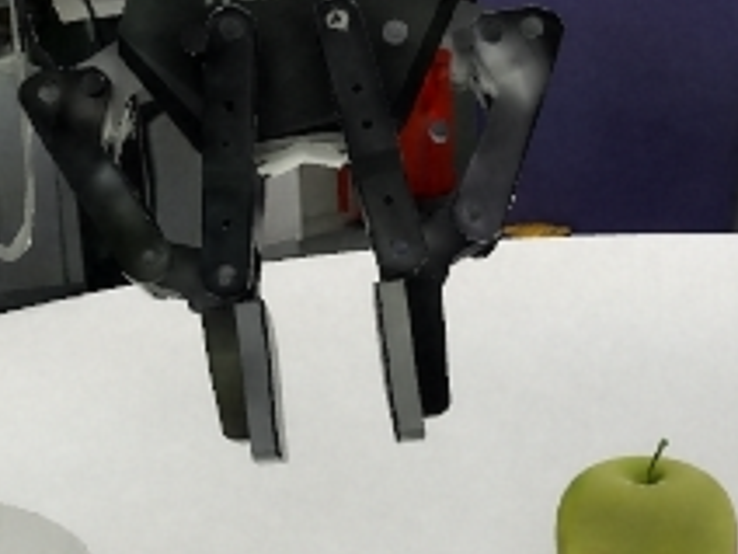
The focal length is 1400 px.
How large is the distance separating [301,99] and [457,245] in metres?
0.051

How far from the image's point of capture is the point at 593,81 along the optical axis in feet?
6.585

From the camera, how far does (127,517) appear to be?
26.02 inches

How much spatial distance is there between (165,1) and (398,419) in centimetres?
11.5

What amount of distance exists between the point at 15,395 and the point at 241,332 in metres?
0.564

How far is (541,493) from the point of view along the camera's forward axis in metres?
0.668

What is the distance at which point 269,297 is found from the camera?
106.6 cm

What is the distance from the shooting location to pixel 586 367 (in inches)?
33.88

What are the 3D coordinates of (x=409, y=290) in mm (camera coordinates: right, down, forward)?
(9, 3, 330)

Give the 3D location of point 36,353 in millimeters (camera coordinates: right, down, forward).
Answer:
(-224, 52, 944)

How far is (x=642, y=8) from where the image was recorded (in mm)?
1966

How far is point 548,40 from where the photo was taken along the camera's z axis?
0.335 metres

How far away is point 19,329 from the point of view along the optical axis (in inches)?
39.68

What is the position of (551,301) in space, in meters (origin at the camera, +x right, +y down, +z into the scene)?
(0.133, 0.018, 1.020)

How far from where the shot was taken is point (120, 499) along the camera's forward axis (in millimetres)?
683
